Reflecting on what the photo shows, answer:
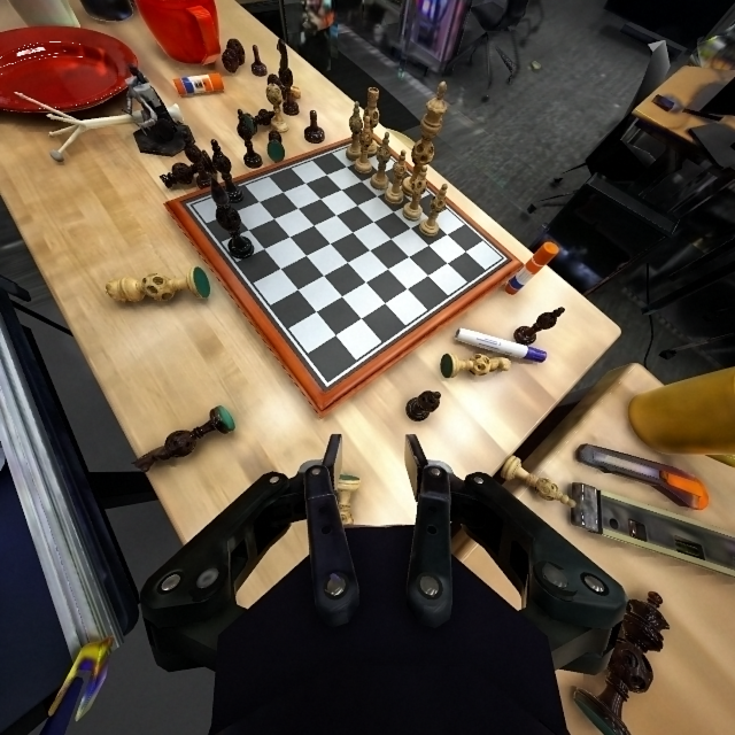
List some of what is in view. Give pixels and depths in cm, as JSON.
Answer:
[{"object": "grey figurine", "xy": [160, 138], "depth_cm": 42.1}]

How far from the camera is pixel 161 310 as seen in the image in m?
0.316

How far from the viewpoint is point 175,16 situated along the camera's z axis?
450 millimetres

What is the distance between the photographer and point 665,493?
29.5 centimetres

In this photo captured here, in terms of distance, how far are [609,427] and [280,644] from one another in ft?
1.368

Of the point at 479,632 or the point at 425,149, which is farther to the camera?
the point at 425,149

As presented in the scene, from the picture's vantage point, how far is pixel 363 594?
0.238 feet

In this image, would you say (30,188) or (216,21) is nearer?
(30,188)

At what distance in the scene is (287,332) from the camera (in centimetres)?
30.1

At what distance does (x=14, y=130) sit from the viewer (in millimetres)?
397

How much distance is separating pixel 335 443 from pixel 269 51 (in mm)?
864

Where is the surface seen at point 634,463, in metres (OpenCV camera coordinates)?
(0.308, 0.110, 0.297)

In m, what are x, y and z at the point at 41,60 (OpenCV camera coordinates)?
(-0.583, -0.550, 0.461)

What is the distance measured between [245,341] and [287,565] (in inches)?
9.43

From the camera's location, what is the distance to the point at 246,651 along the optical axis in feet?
0.202

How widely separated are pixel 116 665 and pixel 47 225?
1367 mm

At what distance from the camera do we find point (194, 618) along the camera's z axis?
0.232 ft

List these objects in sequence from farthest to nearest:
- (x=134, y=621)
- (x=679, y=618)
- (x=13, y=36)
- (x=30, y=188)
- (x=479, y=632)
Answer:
(x=13, y=36), (x=30, y=188), (x=134, y=621), (x=679, y=618), (x=479, y=632)
